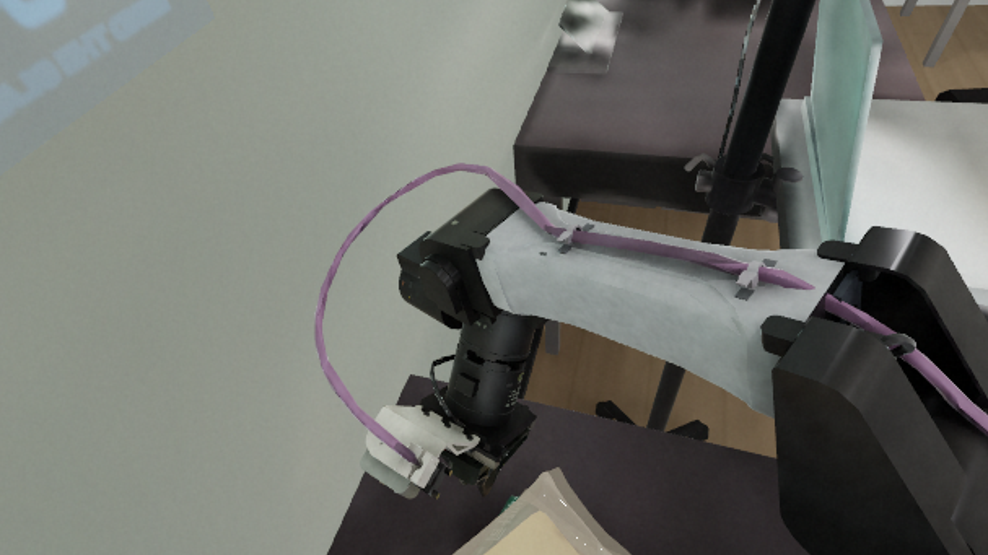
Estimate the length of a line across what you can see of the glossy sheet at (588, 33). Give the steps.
Physical size ≈ 13.1 cm
Edges: (558, 25), (615, 41)
Apparent size = √((615 − 558)² + (41 − 25)²) = 59 px
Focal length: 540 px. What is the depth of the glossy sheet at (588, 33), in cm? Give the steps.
Distance = focal length × physical size ÷ apparent size = 540 × 13.1 ÷ 59 = 119.9 cm
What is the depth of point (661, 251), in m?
0.254
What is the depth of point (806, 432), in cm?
19.5
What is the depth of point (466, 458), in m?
0.404
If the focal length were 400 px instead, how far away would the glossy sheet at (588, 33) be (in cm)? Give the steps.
Distance = focal length × physical size ÷ apparent size = 400 × 13.1 ÷ 59 = 88.8 cm
